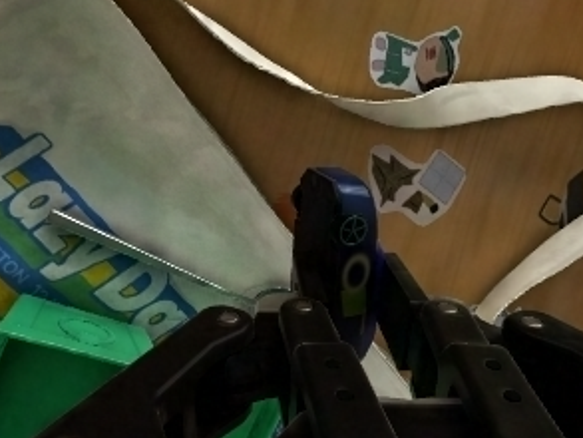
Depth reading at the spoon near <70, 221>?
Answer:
approximately 23.8 cm
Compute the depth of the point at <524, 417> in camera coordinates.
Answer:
approximately 8.3 cm
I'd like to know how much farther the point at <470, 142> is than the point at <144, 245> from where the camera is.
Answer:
approximately 6.9 cm
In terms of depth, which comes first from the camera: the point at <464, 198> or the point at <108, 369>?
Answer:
the point at <108, 369>
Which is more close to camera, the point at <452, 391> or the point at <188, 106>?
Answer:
the point at <452, 391>
